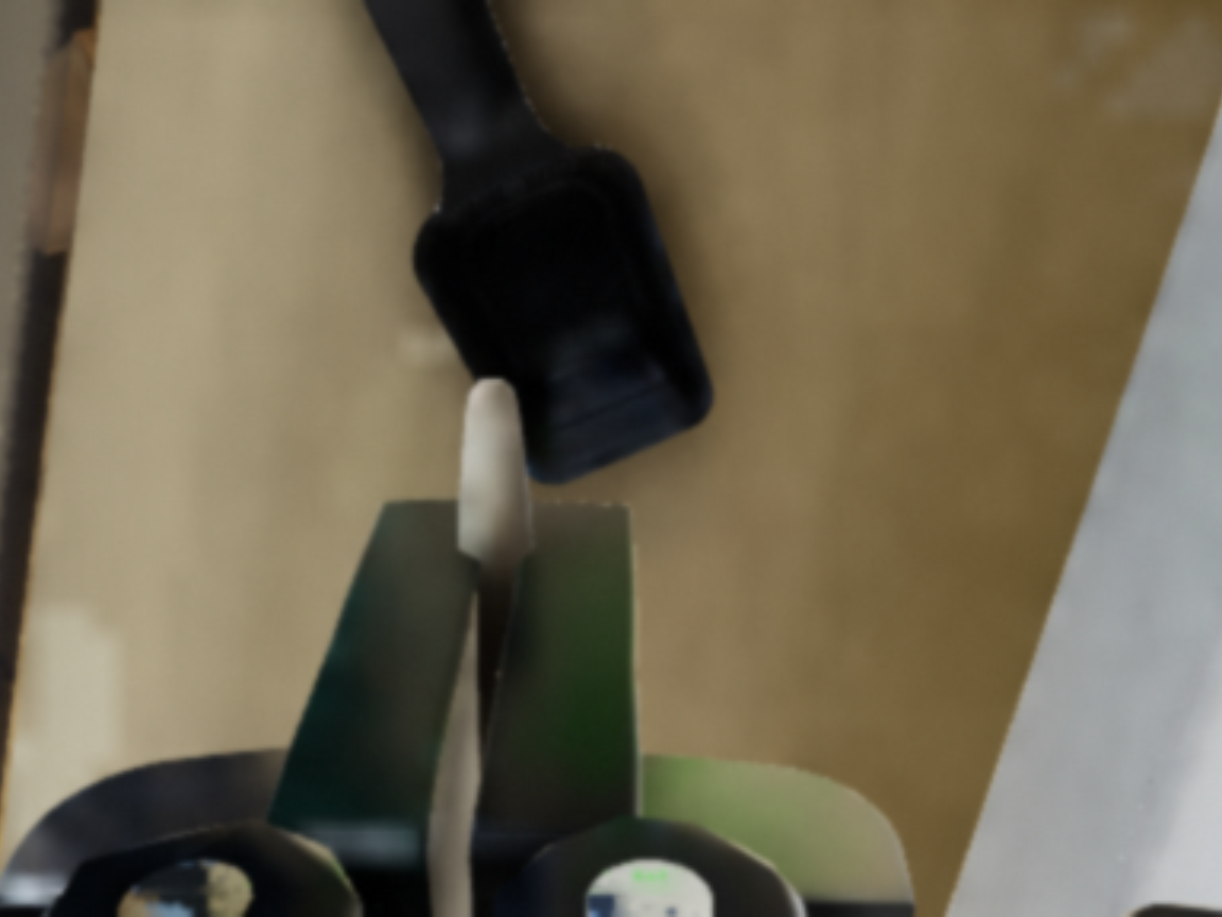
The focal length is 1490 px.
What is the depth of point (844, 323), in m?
0.313
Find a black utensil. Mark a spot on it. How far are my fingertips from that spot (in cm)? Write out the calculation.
Where the fingertips would meet: at (507, 637), depth ≈ 10.0 cm
Black utensil: at (577, 364), depth ≈ 29.9 cm
Ahead = object depth - fingertip depth = 29.9 - 10.0 = 19.9 cm
Right of the fingertips ≈ -0.1 cm
Down from the fingertips ≈ -3.1 cm
Total distance = √(ahead² + right² + down²) = √(19.9² + (-0.1)² + (-3.1)²) = 20.1 cm
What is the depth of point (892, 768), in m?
0.348
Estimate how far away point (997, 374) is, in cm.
32.0
